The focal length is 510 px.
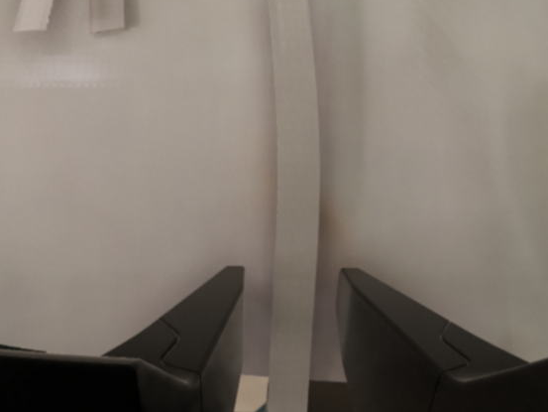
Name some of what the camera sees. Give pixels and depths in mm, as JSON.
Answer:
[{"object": "white strip", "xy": [297, 64], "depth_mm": 112}]

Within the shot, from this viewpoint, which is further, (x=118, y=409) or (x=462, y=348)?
(x=462, y=348)

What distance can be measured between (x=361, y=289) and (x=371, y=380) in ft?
0.057

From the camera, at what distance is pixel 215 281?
0.095m

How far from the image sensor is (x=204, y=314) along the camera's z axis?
0.254 feet

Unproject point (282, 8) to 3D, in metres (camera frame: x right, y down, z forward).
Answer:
(0.003, -0.046, 0.113)

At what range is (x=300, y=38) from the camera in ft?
0.369

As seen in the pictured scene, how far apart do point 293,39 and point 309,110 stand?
17 mm

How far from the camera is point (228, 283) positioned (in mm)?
94

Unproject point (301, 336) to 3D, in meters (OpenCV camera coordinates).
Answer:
(0.006, 0.029, 0.110)

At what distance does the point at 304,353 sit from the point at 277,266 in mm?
21

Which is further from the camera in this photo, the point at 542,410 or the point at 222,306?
the point at 222,306

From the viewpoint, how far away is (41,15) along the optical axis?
11.0cm

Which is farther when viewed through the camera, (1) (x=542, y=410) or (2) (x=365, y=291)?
(2) (x=365, y=291)

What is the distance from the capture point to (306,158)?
11.1 centimetres

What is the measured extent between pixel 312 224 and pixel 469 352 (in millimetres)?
52

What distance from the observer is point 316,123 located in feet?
0.365

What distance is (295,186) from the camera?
11.1 cm
